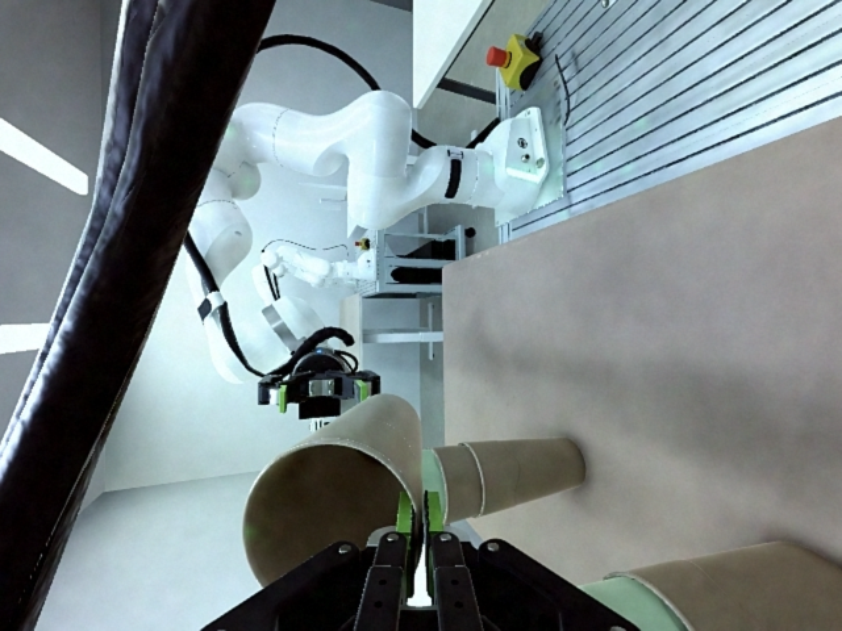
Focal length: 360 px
tool tip to the brown cup at (x=562, y=463), distance please

342 millimetres

